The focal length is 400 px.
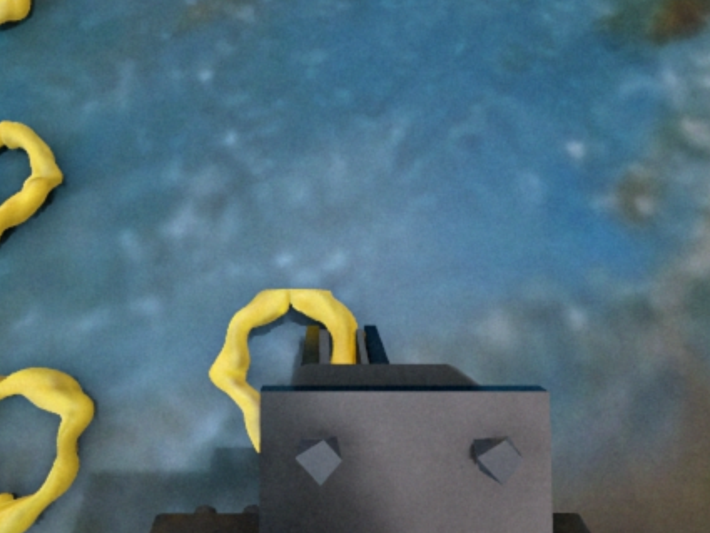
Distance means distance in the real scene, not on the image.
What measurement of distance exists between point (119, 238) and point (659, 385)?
0.229 meters

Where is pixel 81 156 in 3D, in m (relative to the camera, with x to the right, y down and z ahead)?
(-0.126, -0.050, 0.171)

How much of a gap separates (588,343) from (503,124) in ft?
0.333

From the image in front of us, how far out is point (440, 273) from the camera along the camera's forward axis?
0.176 meters

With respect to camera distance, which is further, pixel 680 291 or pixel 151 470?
pixel 680 291

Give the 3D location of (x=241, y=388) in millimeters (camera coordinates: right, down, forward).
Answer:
(-38, 40, 132)

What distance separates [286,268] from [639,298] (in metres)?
0.147

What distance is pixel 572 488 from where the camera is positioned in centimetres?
16.4

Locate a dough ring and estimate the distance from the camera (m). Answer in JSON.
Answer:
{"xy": [346, 324], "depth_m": 0.138}

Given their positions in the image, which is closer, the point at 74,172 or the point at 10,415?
the point at 10,415

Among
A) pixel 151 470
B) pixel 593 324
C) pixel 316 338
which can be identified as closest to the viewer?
pixel 316 338

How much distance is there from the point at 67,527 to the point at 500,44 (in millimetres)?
276

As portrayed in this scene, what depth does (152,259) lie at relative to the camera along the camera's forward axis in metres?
0.165

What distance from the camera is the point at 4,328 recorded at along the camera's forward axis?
15.4cm

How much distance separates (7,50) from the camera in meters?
0.177

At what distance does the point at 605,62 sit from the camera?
20.3 cm

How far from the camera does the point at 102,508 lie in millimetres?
146

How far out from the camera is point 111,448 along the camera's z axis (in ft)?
0.493
